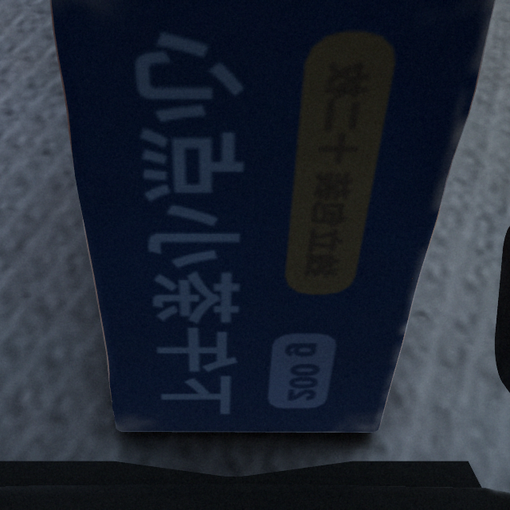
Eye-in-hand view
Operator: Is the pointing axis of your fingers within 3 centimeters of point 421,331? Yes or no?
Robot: no
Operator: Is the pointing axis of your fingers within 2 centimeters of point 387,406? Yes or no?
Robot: no
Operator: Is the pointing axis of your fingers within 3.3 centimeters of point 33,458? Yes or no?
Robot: no
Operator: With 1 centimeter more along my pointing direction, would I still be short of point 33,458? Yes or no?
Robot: yes
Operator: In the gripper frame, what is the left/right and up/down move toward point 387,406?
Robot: 3.1 centimeters to the right, 3.7 centimeters down
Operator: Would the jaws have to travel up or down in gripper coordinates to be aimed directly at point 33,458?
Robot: down
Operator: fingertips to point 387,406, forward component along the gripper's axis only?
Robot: 4.0 centimeters
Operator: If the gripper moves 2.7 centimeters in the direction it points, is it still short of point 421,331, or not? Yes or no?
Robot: yes
